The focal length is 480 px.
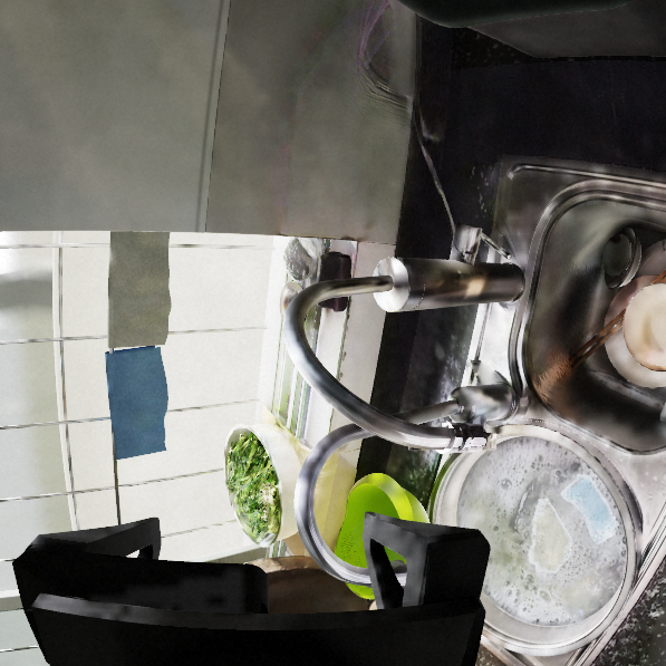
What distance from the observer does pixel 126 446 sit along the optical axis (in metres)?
0.636

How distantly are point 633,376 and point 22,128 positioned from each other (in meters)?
0.803

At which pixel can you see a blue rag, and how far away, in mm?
(133, 369), 611 mm

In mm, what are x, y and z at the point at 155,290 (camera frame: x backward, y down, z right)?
(-600, -57, -235)

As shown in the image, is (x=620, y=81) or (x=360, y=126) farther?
(x=360, y=126)

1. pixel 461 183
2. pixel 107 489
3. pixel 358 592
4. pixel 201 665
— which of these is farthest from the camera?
pixel 107 489

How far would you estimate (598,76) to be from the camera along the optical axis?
1.504 feet

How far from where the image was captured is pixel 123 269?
1.843 ft

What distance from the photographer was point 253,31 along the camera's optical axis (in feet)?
1.494

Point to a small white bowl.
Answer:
(649,319)

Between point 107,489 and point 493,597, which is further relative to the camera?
point 107,489

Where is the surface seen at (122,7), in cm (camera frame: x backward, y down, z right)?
(-36.6, -32.9, -20.1)

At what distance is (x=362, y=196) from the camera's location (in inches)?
24.06

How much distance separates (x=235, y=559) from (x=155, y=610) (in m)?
0.844

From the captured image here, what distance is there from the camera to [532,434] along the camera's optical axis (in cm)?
57.8

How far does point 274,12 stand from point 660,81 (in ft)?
1.470

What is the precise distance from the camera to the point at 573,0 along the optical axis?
0.287 m

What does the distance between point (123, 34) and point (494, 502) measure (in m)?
0.778

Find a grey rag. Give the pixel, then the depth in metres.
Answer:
(144,267), 0.576 metres

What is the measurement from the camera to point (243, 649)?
0.279ft
